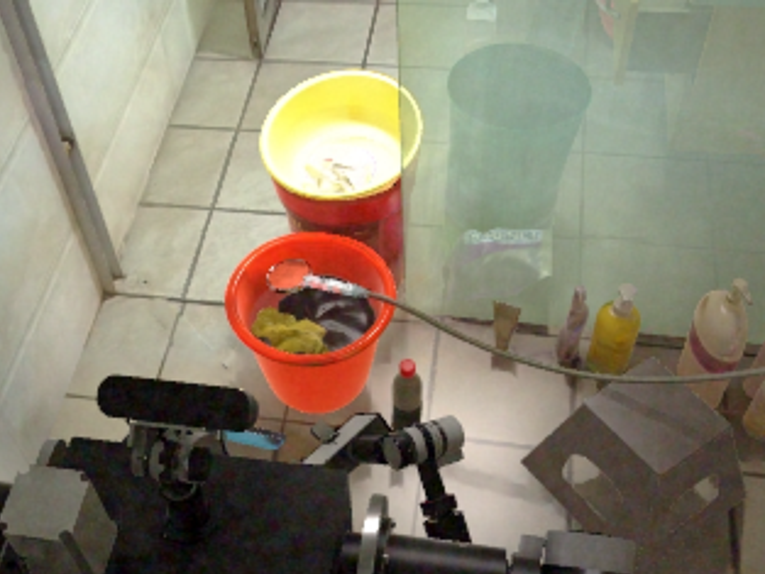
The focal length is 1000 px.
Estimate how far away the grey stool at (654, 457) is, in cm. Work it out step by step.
Physical size ~ 33.2 cm
Opposite edges: (581, 525), (711, 406)
Size in pixels = sqrt((711 - 581)**2 + (525 - 406)**2) = 176 px
Depth = focal length * physical size / size in pixels = 1000 * 33.2 / 176 = 188.6 cm
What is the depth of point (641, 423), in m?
1.781
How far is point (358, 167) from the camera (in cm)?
205.1
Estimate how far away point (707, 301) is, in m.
1.932
